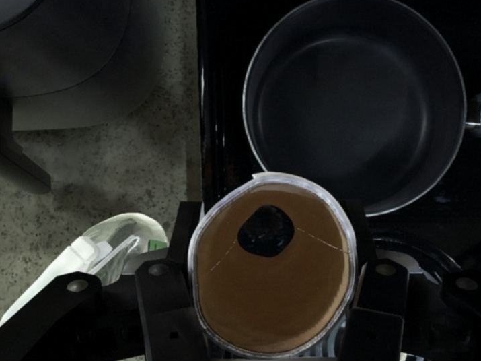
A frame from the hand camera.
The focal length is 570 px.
For the fingers to line up with the black pot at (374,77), the hand should shift 4 in to the right.
From the fingertips, the distance to the paper towel roll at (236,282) comes to 3 in.
Along the tool axis, the black pot sits beyond the tool tip by 16 in.
Measured along the approach axis, the fingertips are short of the surface at (109,56) by 12 in.
Seen from the camera, the surface at (448,150) lies at a depth of 20 in.
The lateral shift required before the jaws line up with the surface at (448,150) is 6 in to the right.
